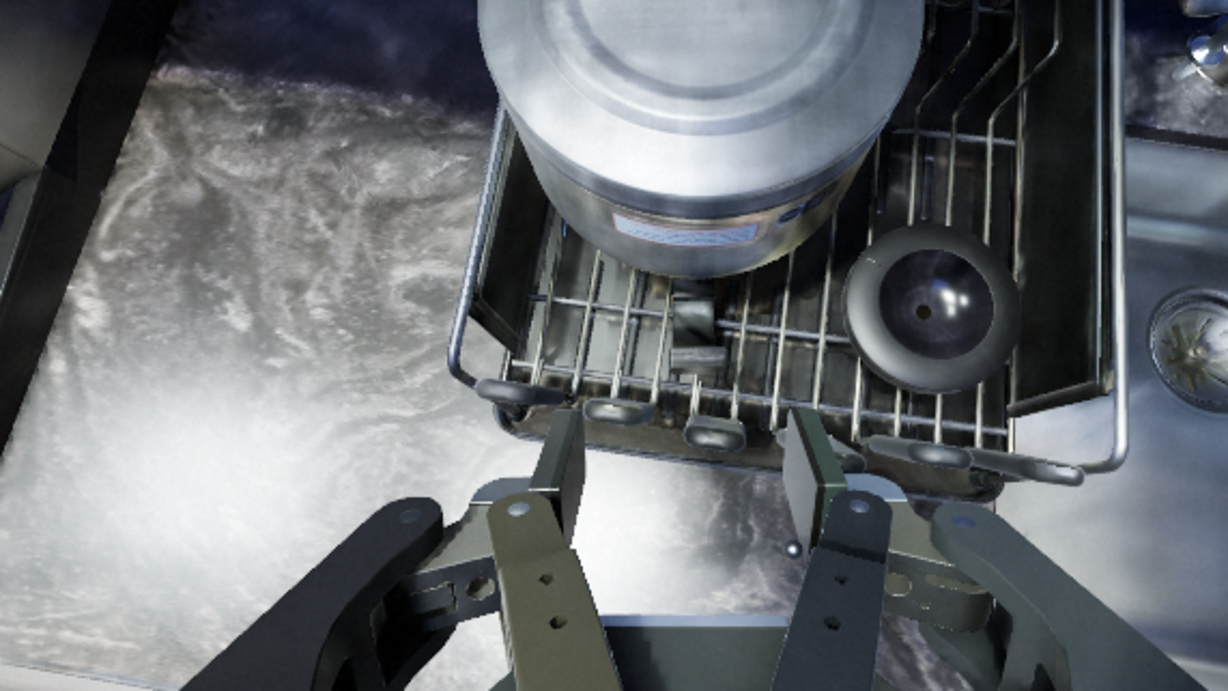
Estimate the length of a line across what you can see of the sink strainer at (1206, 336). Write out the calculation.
True size ≈ 9.5 cm
Endpoints: (1206, 301), (1206, 399)
Size in pixels = 399 - 301 = 98 px
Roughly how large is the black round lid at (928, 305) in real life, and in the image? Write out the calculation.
True size ≈ 9.0 cm
Endpoints: (869, 246), (994, 372)
Size in pixels = √((994 - 869)² + (372 - 246)²) = 177 px
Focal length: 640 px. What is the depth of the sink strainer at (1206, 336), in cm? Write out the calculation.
Distance = focal length × true size / size in pixels = 640 × 9.5 / 98 = 62.0 cm
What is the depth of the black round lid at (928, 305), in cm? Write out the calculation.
Distance = focal length × true size / size in pixels = 640 × 9.0 / 177 = 32.5 cm
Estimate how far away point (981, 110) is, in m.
0.460
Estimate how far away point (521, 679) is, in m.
0.079
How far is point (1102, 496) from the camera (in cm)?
56.0
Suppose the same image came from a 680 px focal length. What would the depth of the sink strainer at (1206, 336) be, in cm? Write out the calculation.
Distance = focal length × true size / size in pixels = 680 × 9.5 / 98 = 65.9 cm
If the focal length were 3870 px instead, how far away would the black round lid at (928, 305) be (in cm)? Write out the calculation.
Distance = focal length × true size / size in pixels = 3870 × 9.0 / 177 = 196.8 cm
